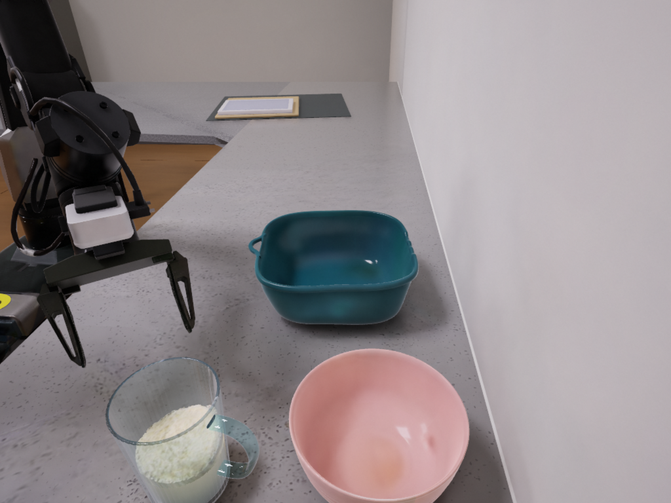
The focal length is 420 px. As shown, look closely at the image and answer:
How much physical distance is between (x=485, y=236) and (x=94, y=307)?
0.53 meters

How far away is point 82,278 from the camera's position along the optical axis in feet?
1.27

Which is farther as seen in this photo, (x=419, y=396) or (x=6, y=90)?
(x=6, y=90)

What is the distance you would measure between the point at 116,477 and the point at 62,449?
7.1cm

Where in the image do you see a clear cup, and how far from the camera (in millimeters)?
[183,460], 309 millimeters

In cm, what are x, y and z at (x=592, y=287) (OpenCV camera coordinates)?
(15.0, 2.1, 24.7)

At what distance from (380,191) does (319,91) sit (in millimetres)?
1210

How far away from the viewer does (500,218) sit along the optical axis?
42.0 centimetres

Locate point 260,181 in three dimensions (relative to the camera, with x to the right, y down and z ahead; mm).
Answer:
(-177, -167, 999)

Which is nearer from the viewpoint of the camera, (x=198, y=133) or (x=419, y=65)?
(x=419, y=65)

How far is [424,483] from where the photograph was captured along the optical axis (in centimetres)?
35.7

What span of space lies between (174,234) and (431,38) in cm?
70.8

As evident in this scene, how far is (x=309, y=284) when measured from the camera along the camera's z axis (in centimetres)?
62.7

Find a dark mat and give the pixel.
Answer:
[307, 102]

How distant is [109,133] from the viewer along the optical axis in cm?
34.7

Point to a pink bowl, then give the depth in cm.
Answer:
[386, 397], 42.5 cm

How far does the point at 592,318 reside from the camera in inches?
9.65

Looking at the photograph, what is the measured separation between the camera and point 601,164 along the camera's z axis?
0.24 meters

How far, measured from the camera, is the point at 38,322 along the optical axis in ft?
2.01

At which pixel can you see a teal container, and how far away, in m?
(344,260), 0.679 m

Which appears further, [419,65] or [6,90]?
[419,65]
